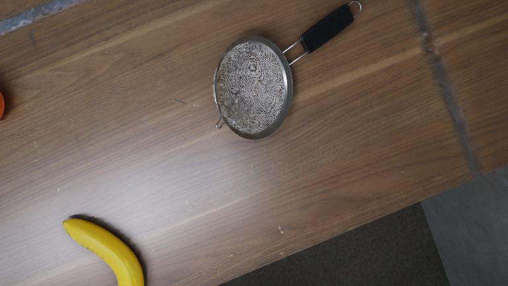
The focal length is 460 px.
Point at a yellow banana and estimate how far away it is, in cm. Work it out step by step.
Location: (104, 245)
Edge pixels: (99, 257), (118, 238)
Apparent size = sqrt((118 - 99)^2 + (257 - 238)^2) = 27 px
Real size ≈ 3.6 cm
Depth = focal length * real size / apparent size = 460 * 3.6 / 27 = 61.3 cm
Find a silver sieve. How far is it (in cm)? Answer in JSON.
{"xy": [308, 42], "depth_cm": 66.4}
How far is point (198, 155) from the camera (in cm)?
68.8
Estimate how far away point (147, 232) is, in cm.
68.9
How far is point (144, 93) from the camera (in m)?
0.675
